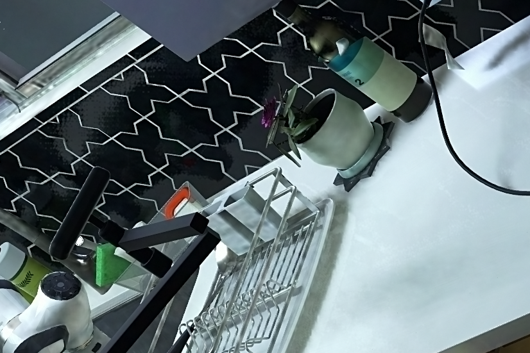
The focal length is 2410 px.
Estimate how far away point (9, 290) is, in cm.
416.1
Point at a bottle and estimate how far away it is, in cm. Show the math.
Position in the image: (330, 45)
Edge pixels: (337, 73), (365, 36)
Size in the image = √((365 - 337)² + (73 - 36)²) = 46 px
Actual size ≈ 7.3 cm
Depth = focal length · actual size / size in the image = 2410 · 7.3 / 46 = 382.5 cm
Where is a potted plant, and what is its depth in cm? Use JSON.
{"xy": [323, 138], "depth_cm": 383.1}
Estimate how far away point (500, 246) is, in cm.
337.9
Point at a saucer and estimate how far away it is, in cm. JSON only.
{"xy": [348, 175], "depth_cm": 388.7}
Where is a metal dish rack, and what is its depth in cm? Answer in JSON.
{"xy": [218, 339], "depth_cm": 364.7}
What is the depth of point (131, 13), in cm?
345.5
